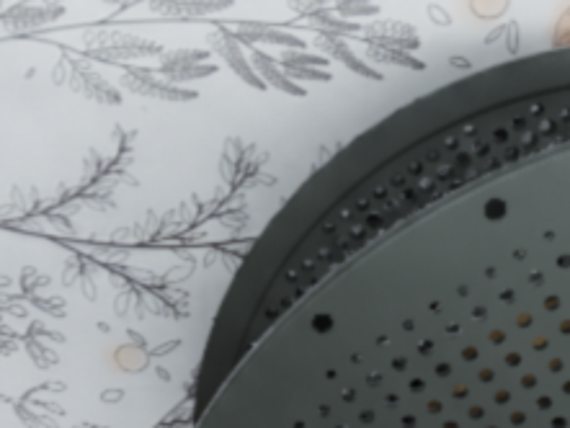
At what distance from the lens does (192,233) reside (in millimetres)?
208

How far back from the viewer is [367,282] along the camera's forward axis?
4.33 inches

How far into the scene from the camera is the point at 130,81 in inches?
7.72

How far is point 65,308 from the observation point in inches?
8.52

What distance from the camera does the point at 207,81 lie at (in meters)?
0.195

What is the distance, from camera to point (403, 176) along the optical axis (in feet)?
0.564

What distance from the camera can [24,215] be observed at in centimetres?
20.8

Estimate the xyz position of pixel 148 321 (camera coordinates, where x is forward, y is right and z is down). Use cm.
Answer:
(21.7, -3.7, 2.9)

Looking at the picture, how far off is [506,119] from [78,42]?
10.0 centimetres

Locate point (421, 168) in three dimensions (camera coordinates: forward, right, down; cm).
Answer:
(17.1, 3.0, -1.0)

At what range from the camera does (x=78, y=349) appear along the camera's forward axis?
0.723 feet

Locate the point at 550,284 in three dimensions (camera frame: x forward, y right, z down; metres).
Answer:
(0.109, 0.037, 0.010)

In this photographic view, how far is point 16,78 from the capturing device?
0.197 meters

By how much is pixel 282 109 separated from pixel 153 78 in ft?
0.103
